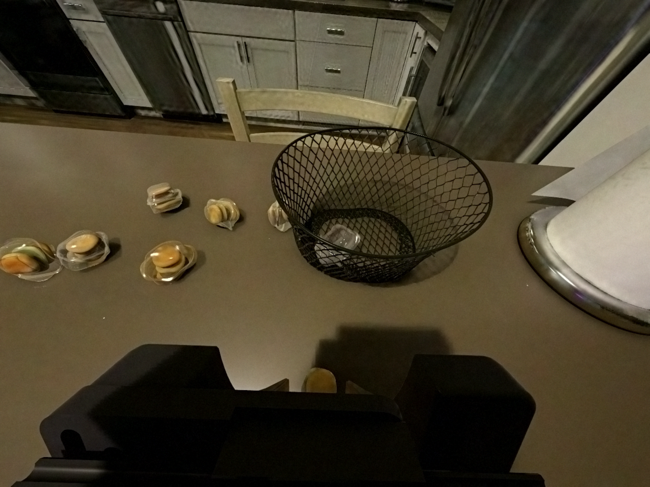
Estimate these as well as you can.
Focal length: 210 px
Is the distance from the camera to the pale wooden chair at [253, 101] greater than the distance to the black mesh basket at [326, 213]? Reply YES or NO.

YES

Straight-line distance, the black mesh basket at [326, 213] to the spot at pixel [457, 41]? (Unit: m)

0.806 metres

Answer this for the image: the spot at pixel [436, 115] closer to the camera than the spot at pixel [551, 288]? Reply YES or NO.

NO

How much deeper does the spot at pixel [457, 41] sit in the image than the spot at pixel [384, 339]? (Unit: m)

0.446 metres

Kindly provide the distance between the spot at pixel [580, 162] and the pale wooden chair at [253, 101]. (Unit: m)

0.711 metres

